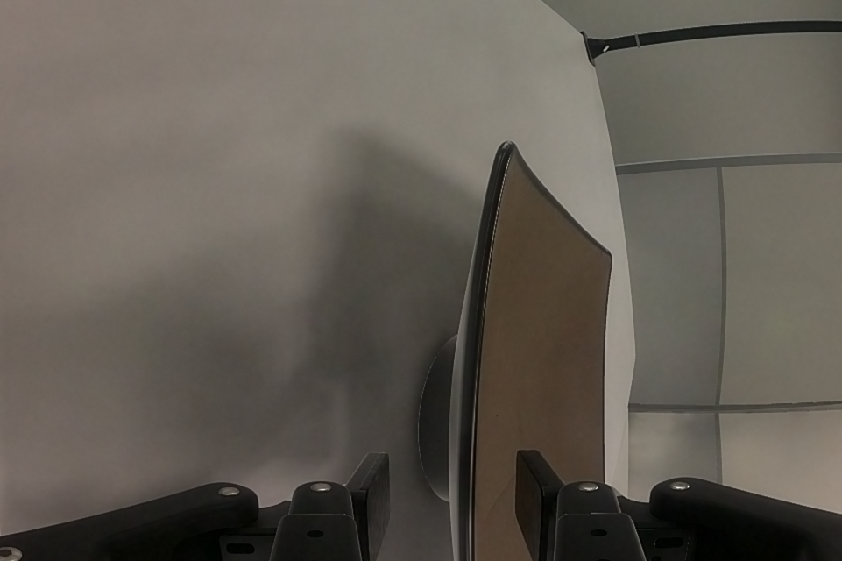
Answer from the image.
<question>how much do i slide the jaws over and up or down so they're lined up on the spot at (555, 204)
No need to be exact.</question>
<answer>Right by 0.05 m, up by 0.10 m.</answer>
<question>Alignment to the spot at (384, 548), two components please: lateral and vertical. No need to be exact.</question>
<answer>Left by 0.03 m, down by 0.05 m.</answer>
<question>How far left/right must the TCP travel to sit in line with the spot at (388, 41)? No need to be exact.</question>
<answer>Left by 0.03 m.</answer>
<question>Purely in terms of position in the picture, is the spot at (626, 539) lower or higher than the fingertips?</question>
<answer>Lower.</answer>
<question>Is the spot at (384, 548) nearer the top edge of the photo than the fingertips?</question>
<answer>No.</answer>
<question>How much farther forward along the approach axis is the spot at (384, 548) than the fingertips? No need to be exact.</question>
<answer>0.04 m.</answer>
